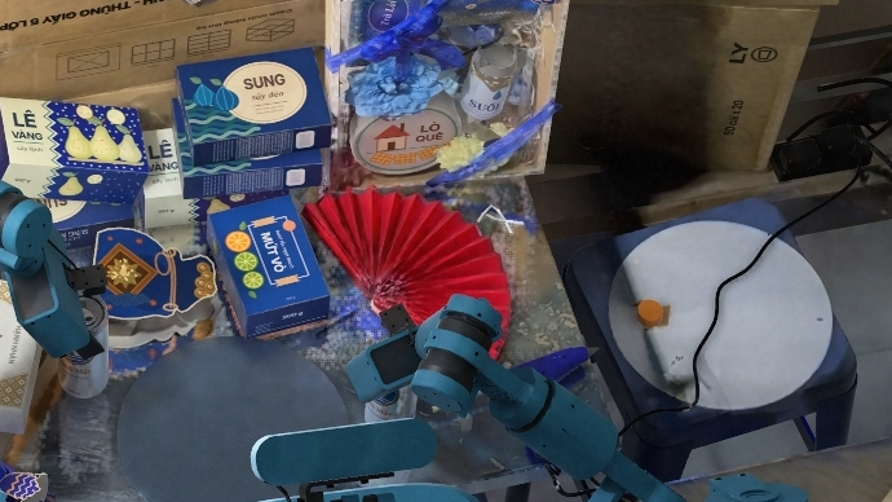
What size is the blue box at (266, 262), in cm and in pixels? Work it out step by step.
Actual size ≈ 14.8 cm
Endpoints: (245, 205), (292, 328)
Apparent size = √((292 − 245)² + (328 − 205)²) = 132 px
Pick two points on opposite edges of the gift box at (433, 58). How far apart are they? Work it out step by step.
Actual size ≈ 25.8 cm
Endpoints: (326, 64), (562, 51)
Apparent size = √((562 − 326)² + (64 − 51)²) = 236 px
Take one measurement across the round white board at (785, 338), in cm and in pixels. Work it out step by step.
Actual size ≈ 12.6 cm
Endpoints: (718, 315), (825, 353)
Apparent size = √((825 − 718)² + (353 − 315)²) = 114 px
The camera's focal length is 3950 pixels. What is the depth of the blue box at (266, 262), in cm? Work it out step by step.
Distance from the camera = focal length × actual size ÷ apparent size = 3950 × 14.8 ÷ 132 = 442.9 cm
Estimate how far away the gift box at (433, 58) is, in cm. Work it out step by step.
Distance from the camera = focal length × actual size ÷ apparent size = 3950 × 25.8 ÷ 236 = 431.8 cm
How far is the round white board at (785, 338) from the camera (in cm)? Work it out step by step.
Distance from the camera = focal length × actual size ÷ apparent size = 3950 × 12.6 ÷ 114 = 436.6 cm
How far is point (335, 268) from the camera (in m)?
4.34
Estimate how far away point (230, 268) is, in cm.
427.8
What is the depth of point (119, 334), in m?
4.29
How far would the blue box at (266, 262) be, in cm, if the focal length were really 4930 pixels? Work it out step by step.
Distance from the camera = focal length × actual size ÷ apparent size = 4930 × 14.8 ÷ 132 = 552.8 cm
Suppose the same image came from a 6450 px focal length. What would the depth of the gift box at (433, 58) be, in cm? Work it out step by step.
Distance from the camera = focal length × actual size ÷ apparent size = 6450 × 25.8 ÷ 236 = 705.1 cm
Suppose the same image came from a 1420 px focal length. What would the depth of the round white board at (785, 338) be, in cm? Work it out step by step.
Distance from the camera = focal length × actual size ÷ apparent size = 1420 × 12.6 ÷ 114 = 156.9 cm
